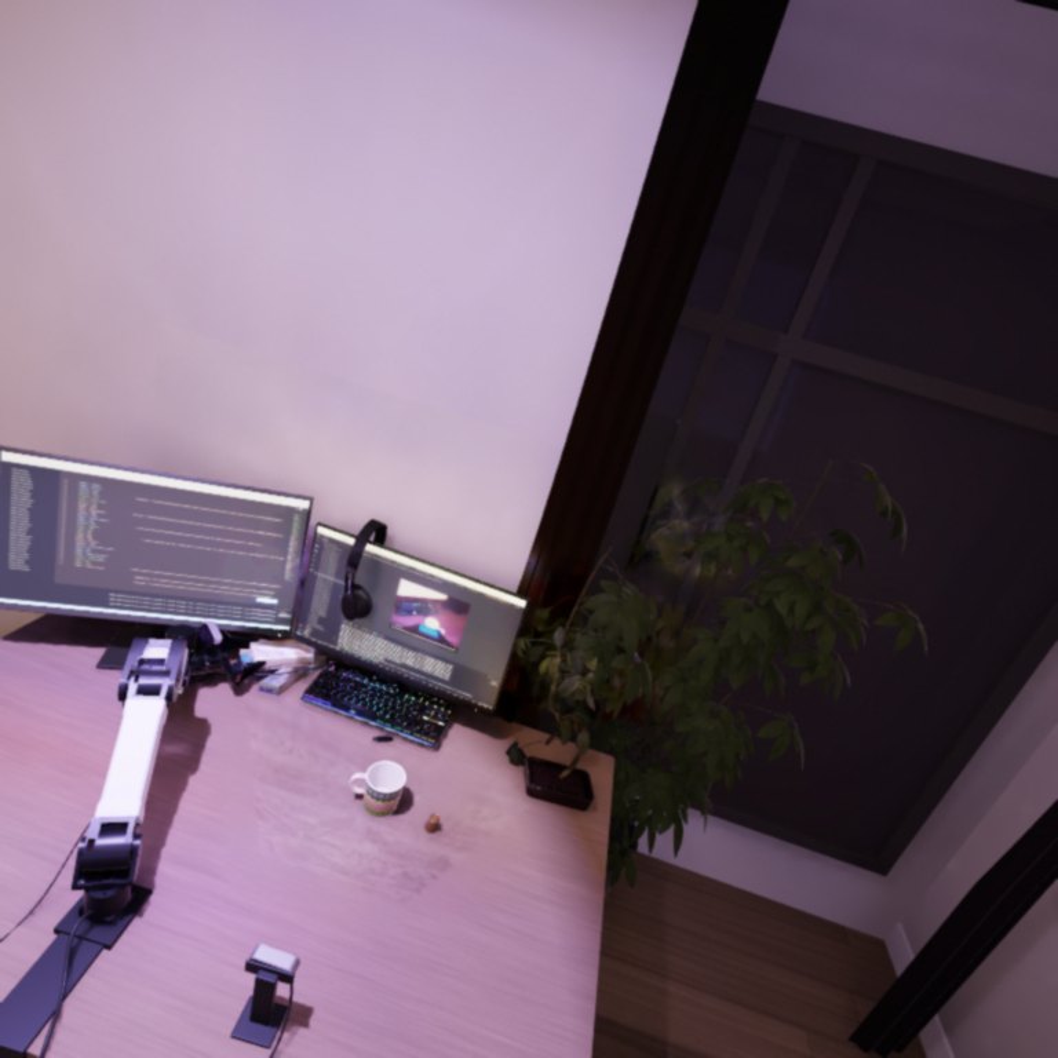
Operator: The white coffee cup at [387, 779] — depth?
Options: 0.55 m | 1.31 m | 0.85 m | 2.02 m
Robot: 1.31 m
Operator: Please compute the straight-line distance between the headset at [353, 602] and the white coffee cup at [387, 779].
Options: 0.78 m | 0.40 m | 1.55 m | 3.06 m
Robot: 0.40 m
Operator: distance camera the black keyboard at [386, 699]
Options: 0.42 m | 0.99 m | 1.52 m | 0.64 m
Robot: 1.52 m
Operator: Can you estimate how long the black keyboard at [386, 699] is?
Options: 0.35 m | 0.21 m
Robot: 0.35 m
